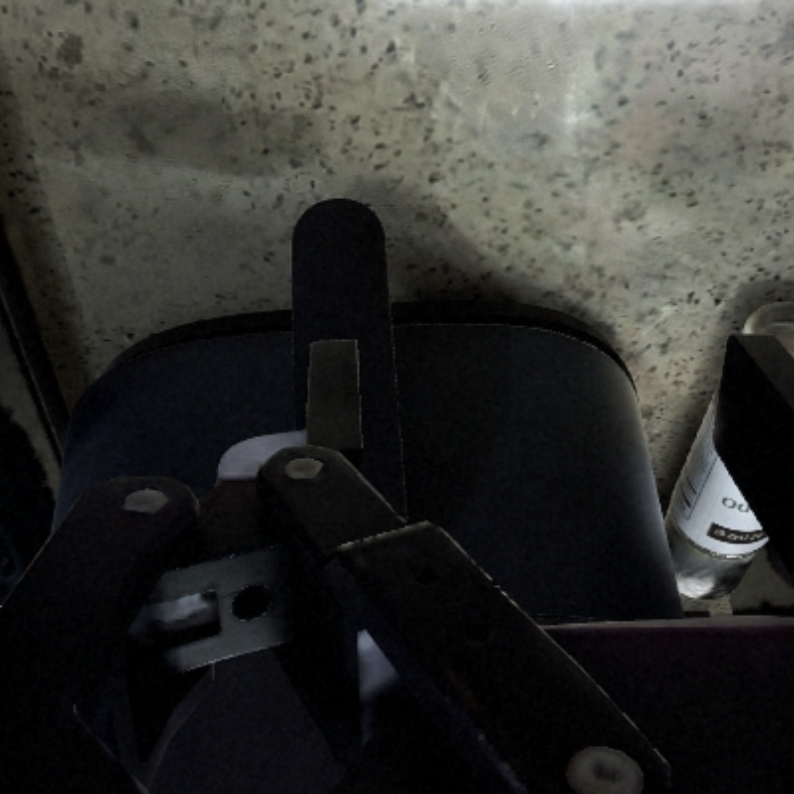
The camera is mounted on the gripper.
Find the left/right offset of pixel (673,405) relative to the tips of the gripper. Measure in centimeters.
12.6 cm right
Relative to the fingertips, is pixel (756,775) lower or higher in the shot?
lower
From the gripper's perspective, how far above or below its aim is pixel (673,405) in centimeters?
15.7 cm down
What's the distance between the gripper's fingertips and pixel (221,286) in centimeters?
27.3 cm
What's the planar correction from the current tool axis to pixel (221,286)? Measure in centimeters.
8.5 cm left / 7.8 cm down
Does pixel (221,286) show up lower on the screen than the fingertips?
no
